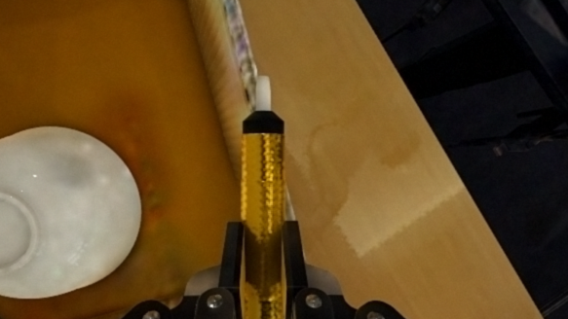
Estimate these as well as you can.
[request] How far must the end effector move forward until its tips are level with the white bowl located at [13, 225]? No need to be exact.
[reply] 3 cm
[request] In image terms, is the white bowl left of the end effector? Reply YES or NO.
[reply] YES
